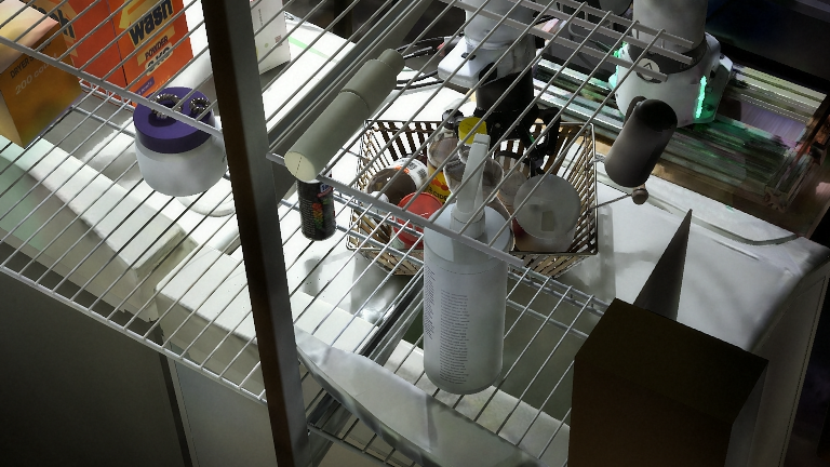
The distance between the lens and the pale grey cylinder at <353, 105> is 119cm.
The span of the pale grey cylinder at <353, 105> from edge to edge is 3cm.
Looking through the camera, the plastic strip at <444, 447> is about 143cm away.
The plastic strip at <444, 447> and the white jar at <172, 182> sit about 48cm from each other.
